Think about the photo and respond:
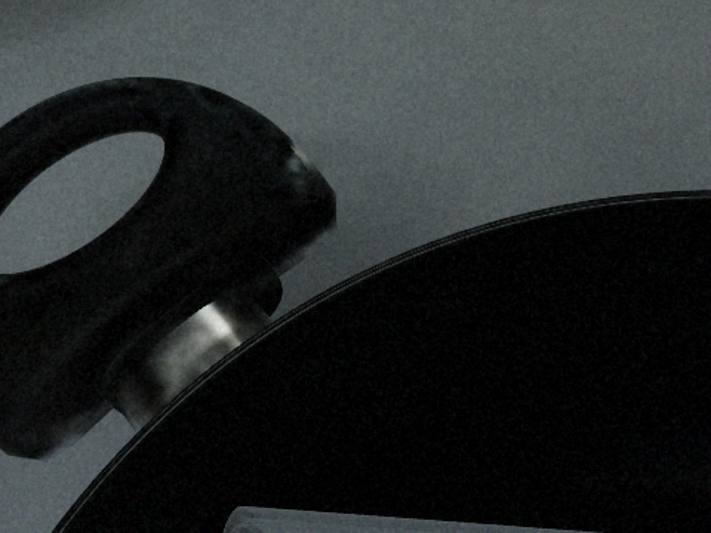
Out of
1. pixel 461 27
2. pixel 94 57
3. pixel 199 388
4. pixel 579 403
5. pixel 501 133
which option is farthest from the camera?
pixel 94 57

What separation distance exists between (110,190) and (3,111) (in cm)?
5.9

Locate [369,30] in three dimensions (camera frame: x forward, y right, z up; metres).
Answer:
(0.355, 0.005, 0.080)

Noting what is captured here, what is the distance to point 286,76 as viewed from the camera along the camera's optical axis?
354 mm

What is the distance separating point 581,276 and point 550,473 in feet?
0.25

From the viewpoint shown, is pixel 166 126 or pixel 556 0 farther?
pixel 556 0

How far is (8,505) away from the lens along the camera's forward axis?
0.990 ft

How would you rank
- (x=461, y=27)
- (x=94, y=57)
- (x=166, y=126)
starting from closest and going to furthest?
(x=166, y=126), (x=461, y=27), (x=94, y=57)

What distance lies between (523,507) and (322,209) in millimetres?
103

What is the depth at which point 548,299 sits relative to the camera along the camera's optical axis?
0.696ft

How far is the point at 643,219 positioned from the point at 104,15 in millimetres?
258

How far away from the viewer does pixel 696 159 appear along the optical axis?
30.5cm

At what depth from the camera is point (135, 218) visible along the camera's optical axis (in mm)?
202

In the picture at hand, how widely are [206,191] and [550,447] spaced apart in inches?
4.50

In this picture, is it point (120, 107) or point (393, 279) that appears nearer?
point (393, 279)

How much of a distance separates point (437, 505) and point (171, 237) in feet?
0.35

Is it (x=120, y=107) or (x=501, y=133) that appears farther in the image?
(x=501, y=133)

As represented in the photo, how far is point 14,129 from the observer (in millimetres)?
211

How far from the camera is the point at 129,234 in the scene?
0.20 meters

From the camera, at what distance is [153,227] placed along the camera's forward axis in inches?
7.86

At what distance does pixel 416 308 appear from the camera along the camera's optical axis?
20.2 centimetres

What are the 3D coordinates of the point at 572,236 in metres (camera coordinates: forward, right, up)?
(0.191, 0.040, 0.006)

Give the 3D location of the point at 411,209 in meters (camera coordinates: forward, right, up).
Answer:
(0.319, 0.017, 0.017)
